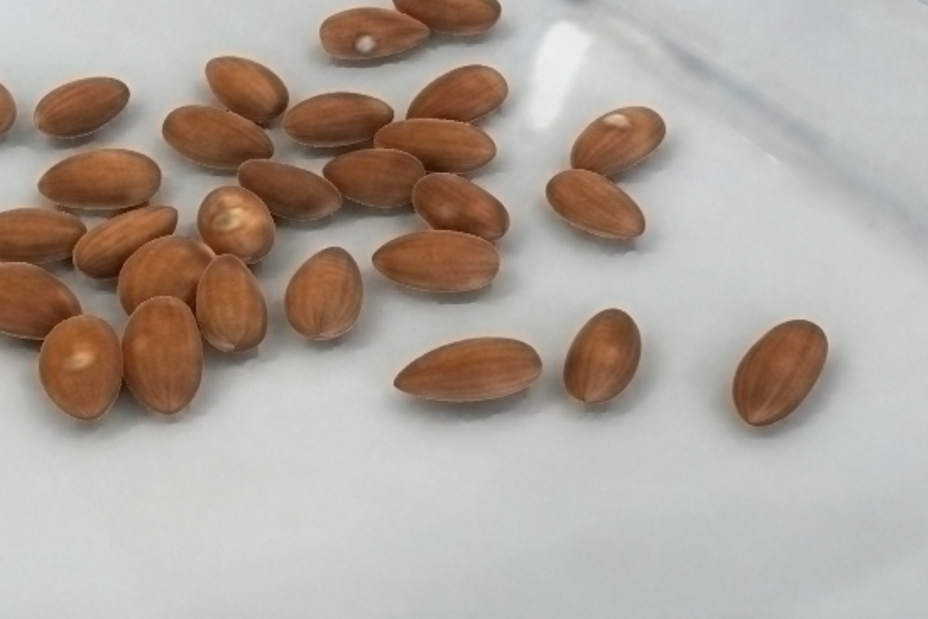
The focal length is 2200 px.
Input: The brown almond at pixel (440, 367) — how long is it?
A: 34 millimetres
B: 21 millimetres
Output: B: 21 millimetres
